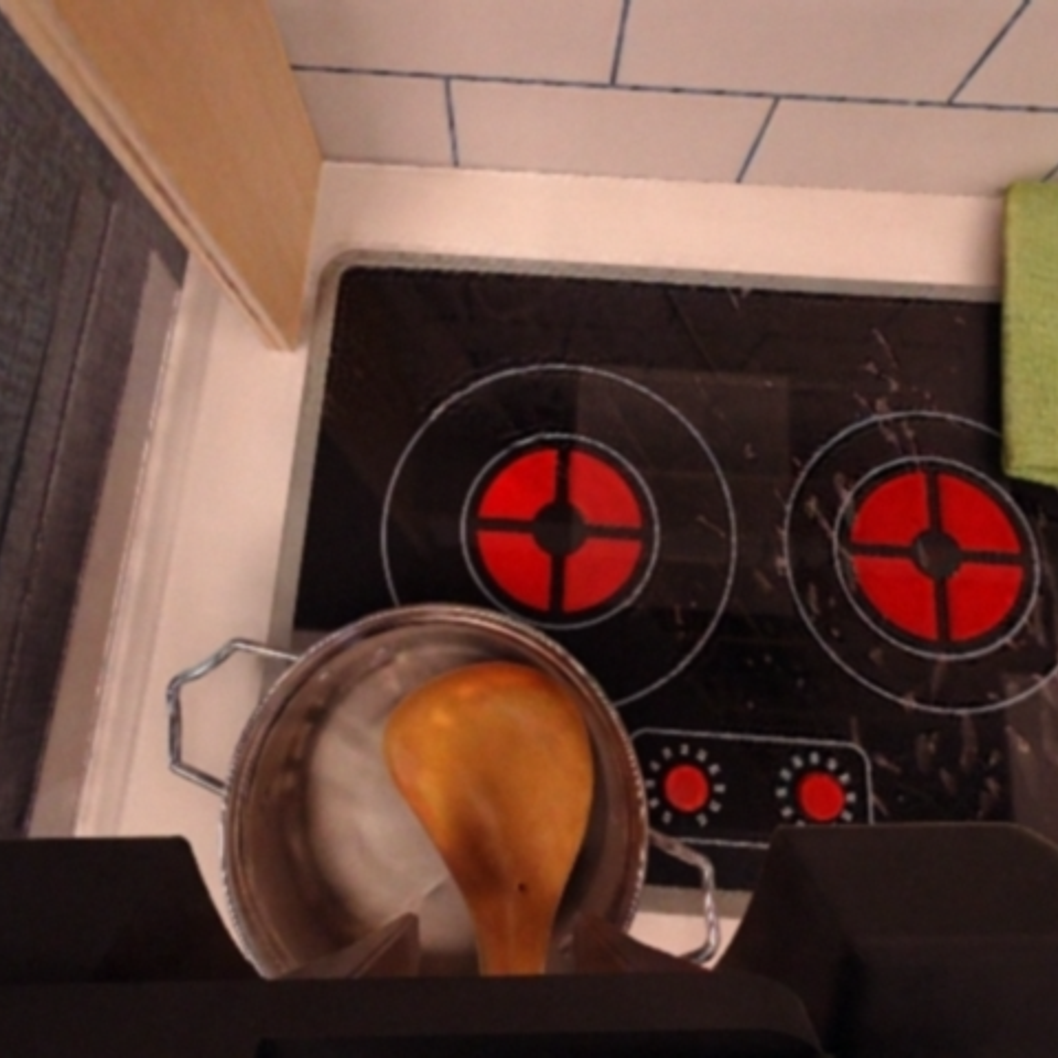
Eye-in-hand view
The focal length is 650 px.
Q: Need the drumstick at 490,746's length. Answer in centimetres.
A: Approx. 5.7 centimetres
Q: What's the grasp width for the drumstick at 490,746, in centimetres?
A: Approx. 4.0 centimetres
